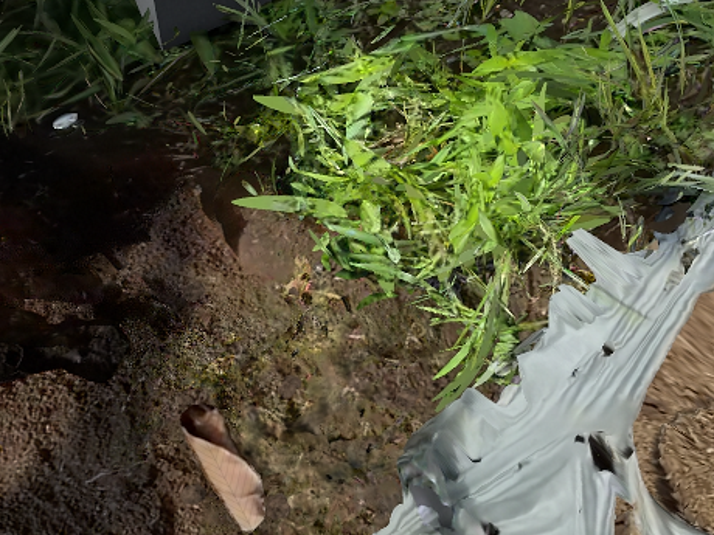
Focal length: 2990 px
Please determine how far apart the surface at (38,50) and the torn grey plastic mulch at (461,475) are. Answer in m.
0.5 m
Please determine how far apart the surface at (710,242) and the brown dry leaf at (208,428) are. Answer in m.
0.3 m
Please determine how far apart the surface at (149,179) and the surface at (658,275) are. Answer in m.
0.4 m
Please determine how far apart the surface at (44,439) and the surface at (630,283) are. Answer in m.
0.4 m
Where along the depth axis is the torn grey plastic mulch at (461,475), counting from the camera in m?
1.8 m
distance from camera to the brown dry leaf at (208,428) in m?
1.9 m
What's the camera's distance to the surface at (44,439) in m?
1.9 m
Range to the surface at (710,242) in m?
1.9 m
